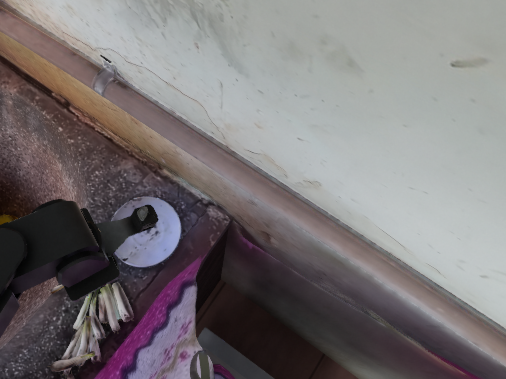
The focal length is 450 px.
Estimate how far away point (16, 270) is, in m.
0.422
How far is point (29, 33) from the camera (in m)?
0.502
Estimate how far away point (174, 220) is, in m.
0.673
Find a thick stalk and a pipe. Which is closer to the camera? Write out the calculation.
Thick stalk: at (129, 314), depth ≈ 62.4 cm
Pipe: at (305, 215), depth ≈ 43.7 cm
Depths: 43.7 < 62.4
Answer: pipe
